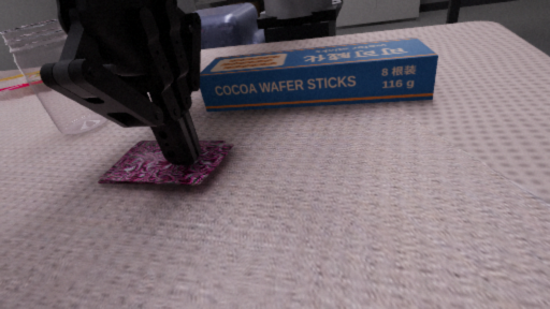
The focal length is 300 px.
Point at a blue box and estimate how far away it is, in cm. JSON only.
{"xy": [367, 70], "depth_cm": 25.7}
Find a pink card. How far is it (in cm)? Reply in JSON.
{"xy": [118, 162], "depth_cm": 25.0}
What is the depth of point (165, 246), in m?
0.171
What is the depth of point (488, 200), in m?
0.161
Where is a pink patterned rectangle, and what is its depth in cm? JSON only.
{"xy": [146, 171], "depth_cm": 22.7}
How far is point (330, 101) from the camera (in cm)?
28.1
